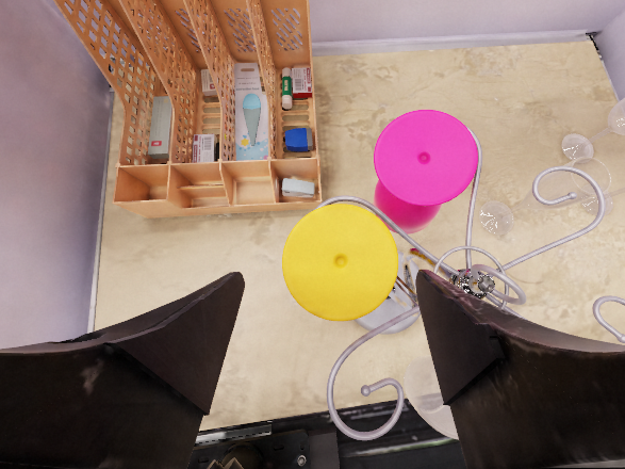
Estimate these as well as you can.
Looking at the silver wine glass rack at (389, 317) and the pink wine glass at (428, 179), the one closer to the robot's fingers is the pink wine glass.
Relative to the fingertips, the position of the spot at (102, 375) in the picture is lower.
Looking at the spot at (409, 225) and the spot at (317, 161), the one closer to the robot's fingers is the spot at (409, 225).
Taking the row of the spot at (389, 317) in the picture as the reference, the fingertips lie above it.
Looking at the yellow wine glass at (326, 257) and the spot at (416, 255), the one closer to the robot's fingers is the yellow wine glass at (326, 257).
